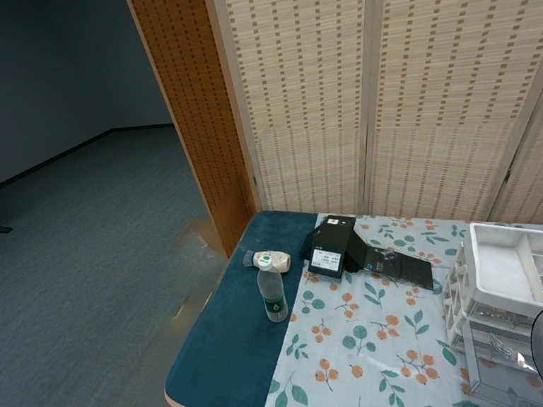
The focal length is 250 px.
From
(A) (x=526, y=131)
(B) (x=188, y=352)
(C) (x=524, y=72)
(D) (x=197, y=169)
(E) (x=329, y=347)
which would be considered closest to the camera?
(E) (x=329, y=347)

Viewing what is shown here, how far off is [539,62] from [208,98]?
1057 millimetres

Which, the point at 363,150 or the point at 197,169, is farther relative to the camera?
the point at 197,169

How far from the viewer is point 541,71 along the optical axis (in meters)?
0.72

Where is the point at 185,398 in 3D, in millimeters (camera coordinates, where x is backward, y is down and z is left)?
(-570, 449, 197)

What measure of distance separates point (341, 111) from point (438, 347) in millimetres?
796

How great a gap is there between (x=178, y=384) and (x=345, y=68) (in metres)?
1.07

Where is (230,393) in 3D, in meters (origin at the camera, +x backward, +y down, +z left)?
(-0.563, 0.432, 0.092)

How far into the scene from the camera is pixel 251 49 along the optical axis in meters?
0.82

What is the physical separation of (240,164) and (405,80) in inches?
27.37

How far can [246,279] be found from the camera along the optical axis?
81.5cm

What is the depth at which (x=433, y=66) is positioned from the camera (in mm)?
811

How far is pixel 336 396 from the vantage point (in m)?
0.53

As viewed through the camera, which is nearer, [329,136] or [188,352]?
[188,352]

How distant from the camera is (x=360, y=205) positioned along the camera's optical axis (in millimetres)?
1214

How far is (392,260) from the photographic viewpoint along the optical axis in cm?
75.7

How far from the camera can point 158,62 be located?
1.07 metres
